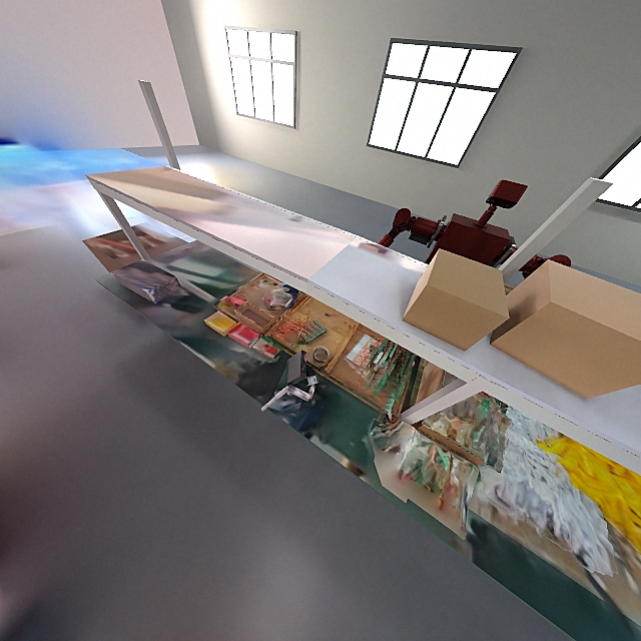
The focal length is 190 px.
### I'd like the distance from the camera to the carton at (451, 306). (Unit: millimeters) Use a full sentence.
The range from the camera to the carton at (451, 306) is 470mm.

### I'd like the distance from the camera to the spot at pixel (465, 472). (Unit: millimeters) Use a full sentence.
The range from the camera to the spot at pixel (465, 472) is 691mm.

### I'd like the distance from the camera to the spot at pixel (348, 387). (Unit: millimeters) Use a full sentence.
The range from the camera to the spot at pixel (348, 387) is 950mm.

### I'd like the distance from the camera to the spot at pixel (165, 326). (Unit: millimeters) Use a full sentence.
The range from the camera to the spot at pixel (165, 326) is 1077mm.

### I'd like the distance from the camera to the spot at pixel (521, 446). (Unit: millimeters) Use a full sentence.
The range from the camera to the spot at pixel (521, 446) is 846mm.

